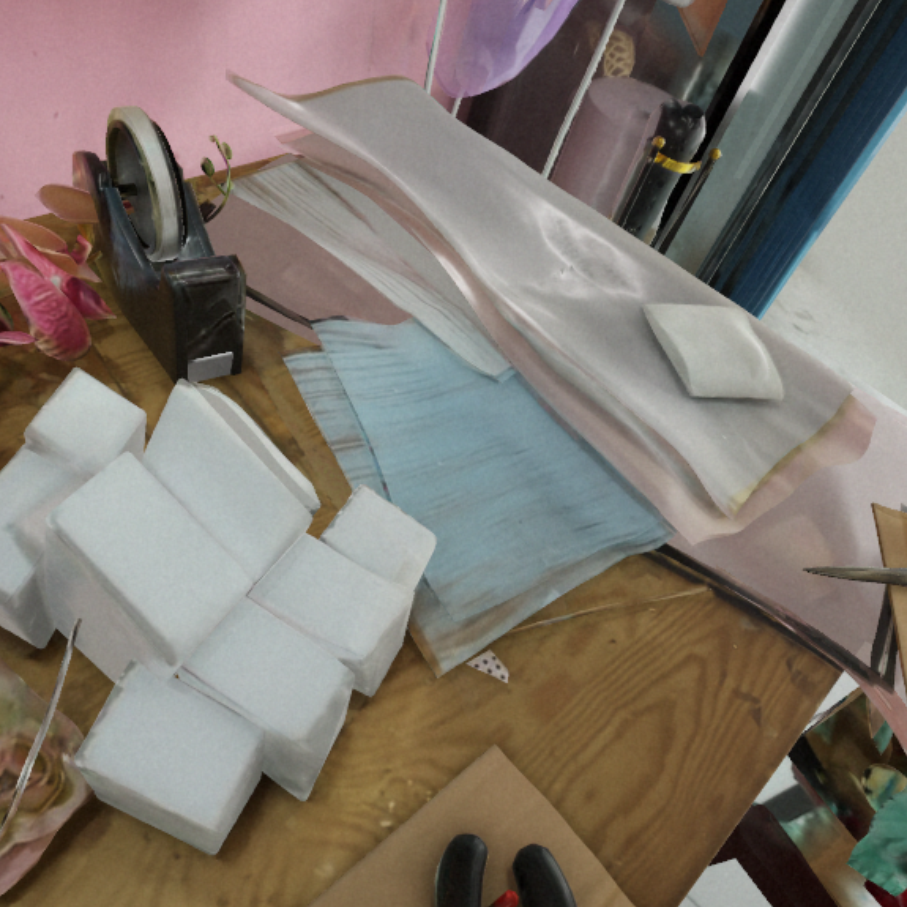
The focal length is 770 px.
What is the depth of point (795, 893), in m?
0.734
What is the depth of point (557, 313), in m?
0.555
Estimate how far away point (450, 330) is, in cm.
51.6
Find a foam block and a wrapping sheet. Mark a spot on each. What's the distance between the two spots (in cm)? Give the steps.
Foam block: pixel (152, 548), depth ≈ 29.5 cm
Wrapping sheet: pixel (472, 199), depth ≈ 58.7 cm
Offset in the image plane ≈ 28.8 cm
Depth offset = 58.7 − 29.5 = 29.2 cm
Distance = √(offset in the image plane² + depth offset²) = √(28.8² + 29.2²) = 41.0 cm
